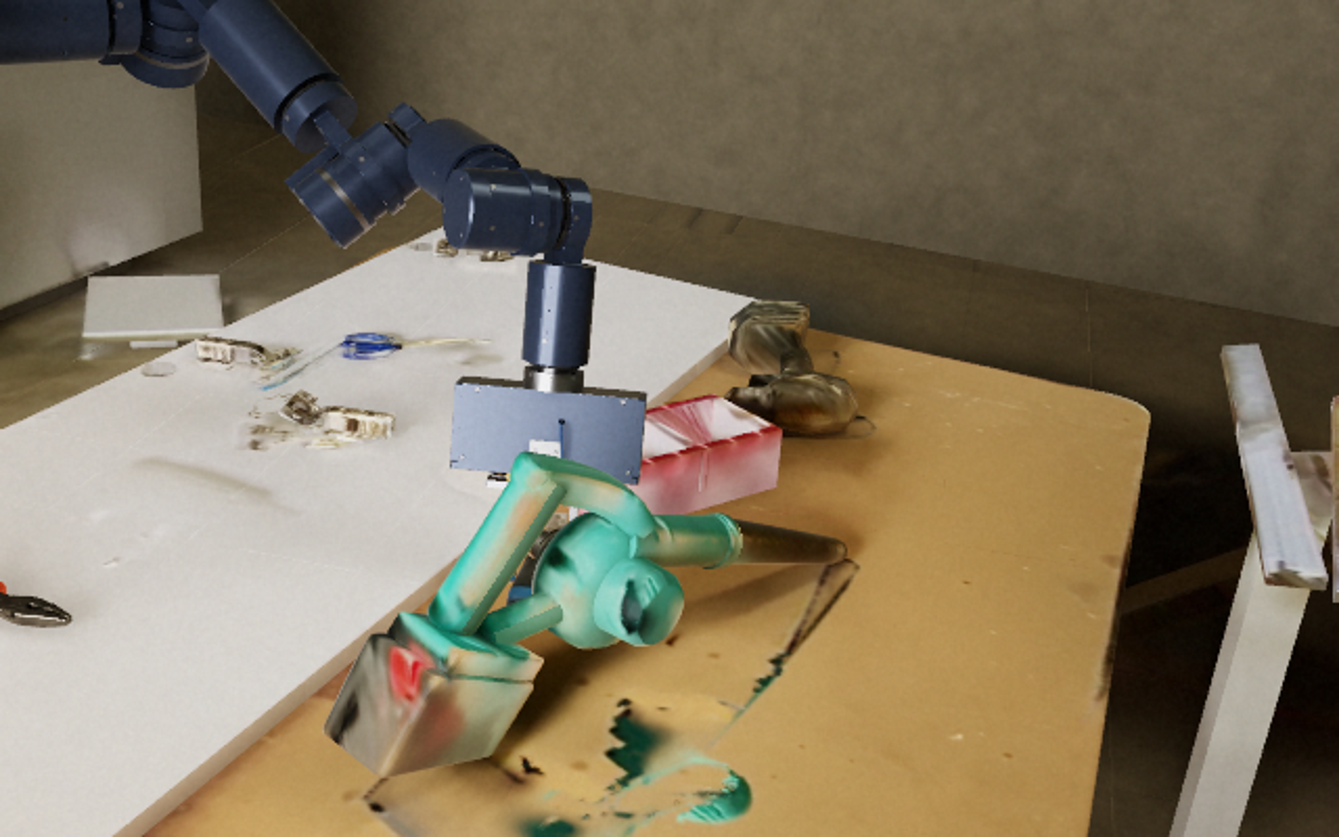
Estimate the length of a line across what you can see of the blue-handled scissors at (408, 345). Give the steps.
True size ≈ 12.9 cm
Edge pixels: (343, 345), (455, 345)
Size in the image = 455 − 343 = 112 px
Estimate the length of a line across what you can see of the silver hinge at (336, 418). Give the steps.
True size ≈ 11.2 cm
Edge pixels: (284, 405), (390, 433)
Size in the image = √((390 − 284)² + (433 − 405)²) = 110 px
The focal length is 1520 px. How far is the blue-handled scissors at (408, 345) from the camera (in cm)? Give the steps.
Depth = focal length × true size ÷ size in the image = 1520 × 12.9 ÷ 112 = 175.1 cm
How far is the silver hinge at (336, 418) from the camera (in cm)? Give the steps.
Depth = focal length × true size ÷ size in the image = 1520 × 11.2 ÷ 110 = 154.8 cm
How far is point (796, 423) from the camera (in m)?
1.660
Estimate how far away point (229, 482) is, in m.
1.437
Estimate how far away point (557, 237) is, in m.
1.230
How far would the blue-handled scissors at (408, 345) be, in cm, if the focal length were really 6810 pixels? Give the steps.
Depth = focal length × true size ÷ size in the image = 6810 × 12.9 ÷ 112 = 784.4 cm
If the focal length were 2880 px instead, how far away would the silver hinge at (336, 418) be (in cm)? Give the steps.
Depth = focal length × true size ÷ size in the image = 2880 × 11.2 ÷ 110 = 293.2 cm
